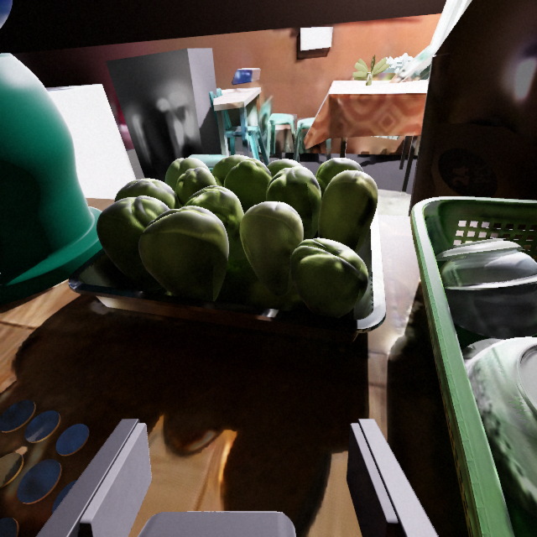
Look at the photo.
(1) Is the chayote located at column 331, row 283 less than 10 cm from the gripper's fingertips?
Solution: no
(2) Which direction and how far sideways to align the fingertips with the coin located at column 7, row 419?
Solution: 21.0 cm to the left
(3) how much do we shift the wrist sideways to center the fingers on the spot at column 265, row 205
Solution: 0.5 cm to the right
(4) gripper has to go left to reach the spot at column 466, row 391?
Solution: no
(5) how far do the fingers have to go forward to get to the coin located at column 7, row 419
Solution: 11.6 cm
(6) In the wrist camera image, what side-to-side and up-down translation aligns the tool tip with the spot at column 339, row 258?
Solution: 6.3 cm to the right and 5.2 cm up
